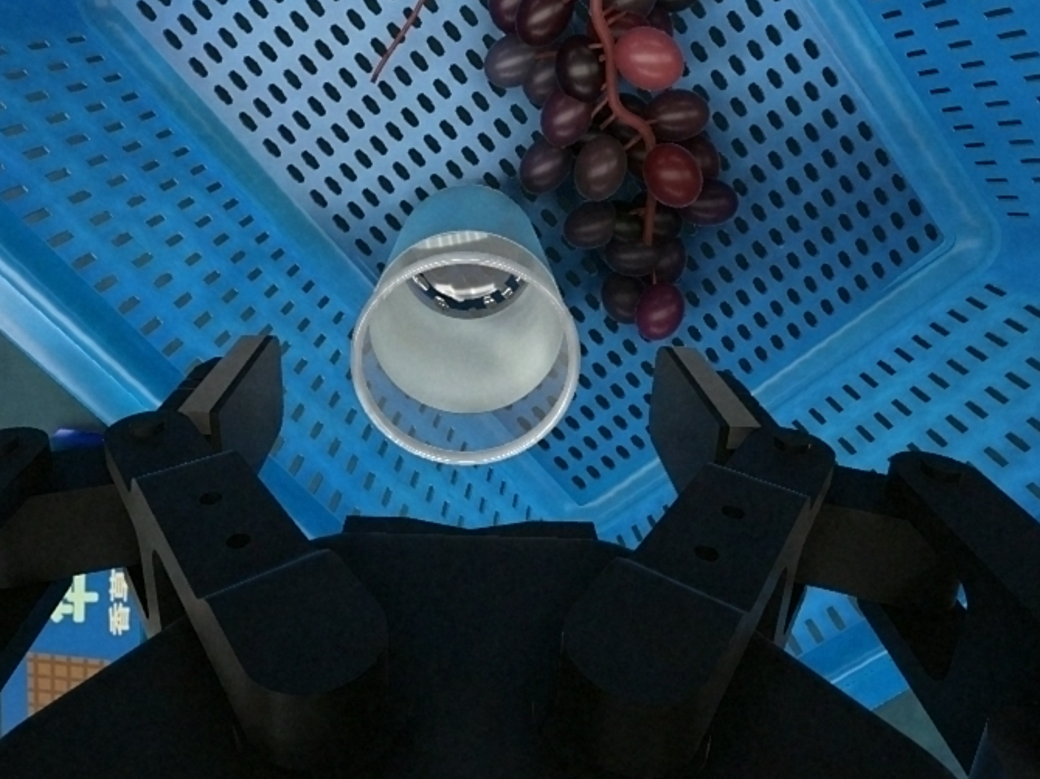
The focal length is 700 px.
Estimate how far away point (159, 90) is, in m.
0.238
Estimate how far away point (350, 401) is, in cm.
22.8
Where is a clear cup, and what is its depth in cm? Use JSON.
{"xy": [454, 377], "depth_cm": 21.1}
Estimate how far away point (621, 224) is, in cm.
24.0
